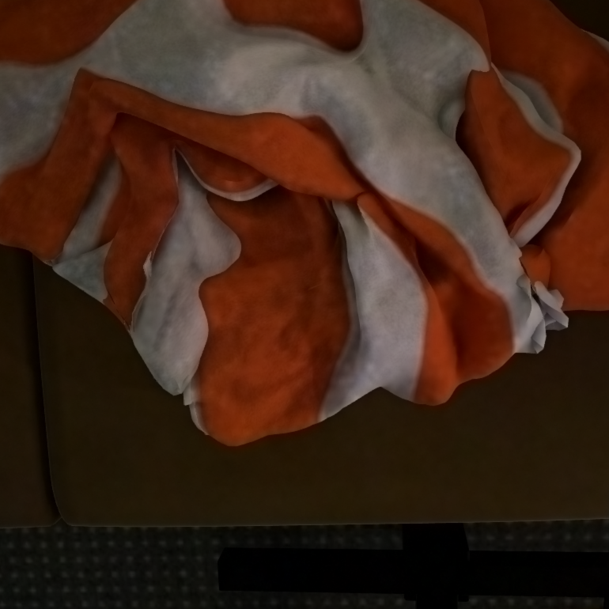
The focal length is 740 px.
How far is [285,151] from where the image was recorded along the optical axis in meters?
0.458

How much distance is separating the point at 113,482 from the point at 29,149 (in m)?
0.301

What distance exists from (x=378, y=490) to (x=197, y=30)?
1.332 ft

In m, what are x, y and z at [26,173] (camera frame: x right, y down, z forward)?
(-0.222, -0.104, 0.599)

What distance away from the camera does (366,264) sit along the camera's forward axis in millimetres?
476

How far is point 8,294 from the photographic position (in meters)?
0.685

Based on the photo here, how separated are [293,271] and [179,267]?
80 mm

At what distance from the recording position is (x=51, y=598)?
1177mm

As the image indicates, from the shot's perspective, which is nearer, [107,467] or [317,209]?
[317,209]

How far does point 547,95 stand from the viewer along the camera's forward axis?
0.523 meters

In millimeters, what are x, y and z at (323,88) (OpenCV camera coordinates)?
(12, -132, 461)

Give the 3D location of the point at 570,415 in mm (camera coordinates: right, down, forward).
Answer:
(229, 96, 628)

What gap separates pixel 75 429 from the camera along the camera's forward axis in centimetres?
68.2

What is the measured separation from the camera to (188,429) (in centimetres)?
66.6

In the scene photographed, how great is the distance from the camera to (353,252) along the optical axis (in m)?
0.474

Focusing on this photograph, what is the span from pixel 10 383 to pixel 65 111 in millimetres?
264

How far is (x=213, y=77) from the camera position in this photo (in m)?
0.449

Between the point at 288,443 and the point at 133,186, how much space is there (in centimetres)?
26.6

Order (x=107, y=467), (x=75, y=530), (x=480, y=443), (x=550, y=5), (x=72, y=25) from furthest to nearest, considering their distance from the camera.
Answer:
(x=75, y=530) → (x=107, y=467) → (x=480, y=443) → (x=72, y=25) → (x=550, y=5)

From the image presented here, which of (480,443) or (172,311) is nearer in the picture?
(172,311)

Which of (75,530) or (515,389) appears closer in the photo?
(515,389)

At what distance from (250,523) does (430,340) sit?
0.952 feet

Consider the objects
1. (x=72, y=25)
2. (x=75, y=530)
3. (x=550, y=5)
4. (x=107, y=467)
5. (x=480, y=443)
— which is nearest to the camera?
(x=550, y=5)
